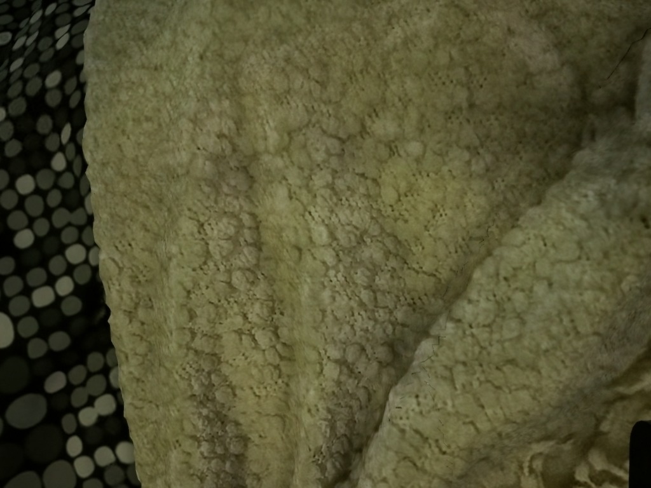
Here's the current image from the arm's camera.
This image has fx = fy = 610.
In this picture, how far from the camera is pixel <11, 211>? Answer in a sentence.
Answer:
Judging by eye, pixel <11, 211> is 15 inches from the camera.
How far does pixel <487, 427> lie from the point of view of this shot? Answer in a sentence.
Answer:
Pixel <487, 427> has a depth from the camera of 11 inches.
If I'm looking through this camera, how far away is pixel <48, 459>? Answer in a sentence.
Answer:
Pixel <48, 459> appears at a camera distance of 15 inches.
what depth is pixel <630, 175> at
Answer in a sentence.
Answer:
The camera depth at pixel <630, 175> is 10 inches.
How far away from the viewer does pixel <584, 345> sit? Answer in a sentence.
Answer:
Along the camera's viewing axis, pixel <584, 345> is 10 inches out.
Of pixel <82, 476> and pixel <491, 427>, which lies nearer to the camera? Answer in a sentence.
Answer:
For pixel <82, 476> versus pixel <491, 427>, closer to the camera is pixel <491, 427>.
